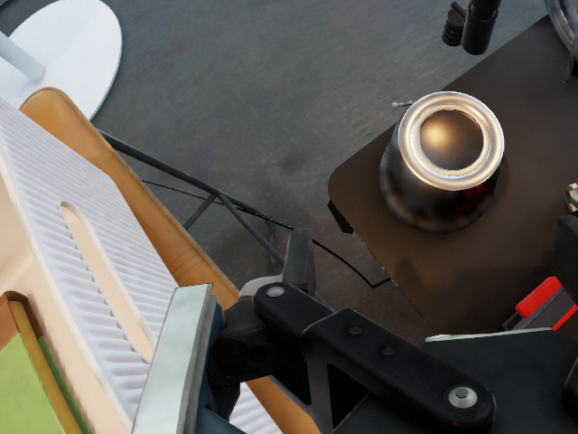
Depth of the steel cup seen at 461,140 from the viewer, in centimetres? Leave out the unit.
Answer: 23.4
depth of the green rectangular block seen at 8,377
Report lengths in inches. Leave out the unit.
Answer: 12.3
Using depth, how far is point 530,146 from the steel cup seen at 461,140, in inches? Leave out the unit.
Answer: 3.7
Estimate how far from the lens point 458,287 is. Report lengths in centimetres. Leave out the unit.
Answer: 28.5
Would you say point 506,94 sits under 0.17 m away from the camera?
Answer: Nope.
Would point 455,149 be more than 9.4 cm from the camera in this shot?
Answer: Yep.
